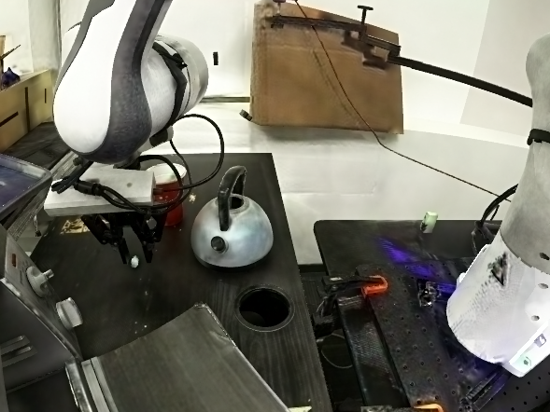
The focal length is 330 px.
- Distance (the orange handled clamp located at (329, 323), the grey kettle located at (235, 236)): 0.195 m.
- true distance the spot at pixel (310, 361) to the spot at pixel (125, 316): 0.264 m.
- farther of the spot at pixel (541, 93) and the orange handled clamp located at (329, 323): The orange handled clamp located at (329, 323).
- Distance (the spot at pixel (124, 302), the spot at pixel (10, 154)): 0.626 m.
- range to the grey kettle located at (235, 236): 0.478 m.
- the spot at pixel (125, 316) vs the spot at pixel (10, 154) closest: The spot at pixel (125, 316).
